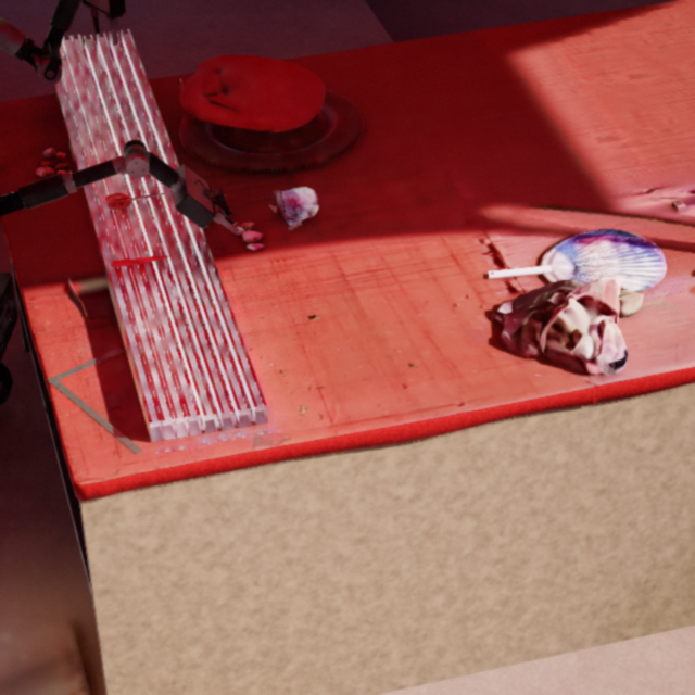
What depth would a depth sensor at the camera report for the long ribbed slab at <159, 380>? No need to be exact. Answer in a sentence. It's 3.9 metres away.
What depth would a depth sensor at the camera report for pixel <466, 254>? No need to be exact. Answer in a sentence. It's 4.3 metres away.
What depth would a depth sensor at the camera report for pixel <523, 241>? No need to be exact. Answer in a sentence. It's 4.4 metres away.
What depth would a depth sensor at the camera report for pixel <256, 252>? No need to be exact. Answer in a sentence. It's 4.4 metres away.
